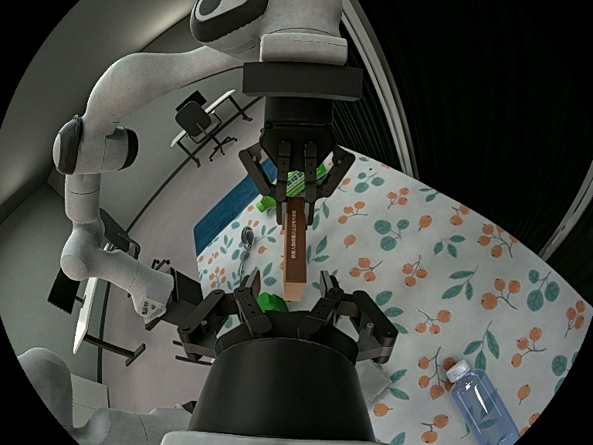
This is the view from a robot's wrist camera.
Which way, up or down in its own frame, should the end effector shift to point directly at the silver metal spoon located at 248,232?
down
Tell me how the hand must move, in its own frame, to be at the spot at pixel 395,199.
8.4 in to the right, 2.3 in up and 8.9 in forward
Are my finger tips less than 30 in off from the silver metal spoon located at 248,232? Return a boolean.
true
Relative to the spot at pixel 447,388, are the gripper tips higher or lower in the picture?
higher
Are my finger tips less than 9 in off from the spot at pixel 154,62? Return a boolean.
false
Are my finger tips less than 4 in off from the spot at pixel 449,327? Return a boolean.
false
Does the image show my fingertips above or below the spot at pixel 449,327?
above
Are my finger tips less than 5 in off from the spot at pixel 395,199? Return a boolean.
false
